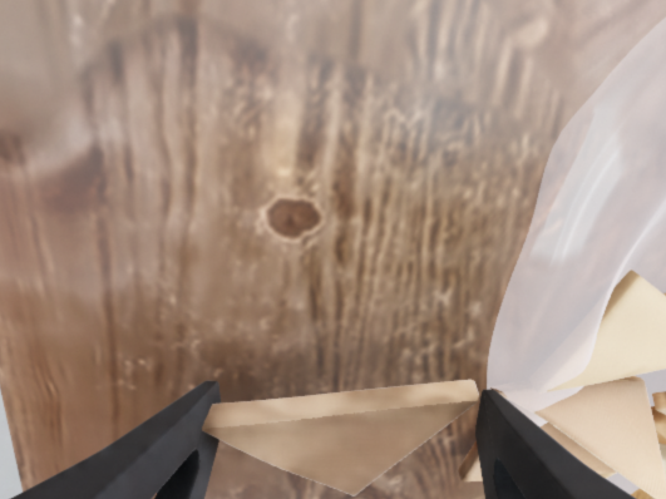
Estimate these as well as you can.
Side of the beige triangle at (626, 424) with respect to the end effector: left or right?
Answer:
Right
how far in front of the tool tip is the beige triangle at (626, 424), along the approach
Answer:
26 mm
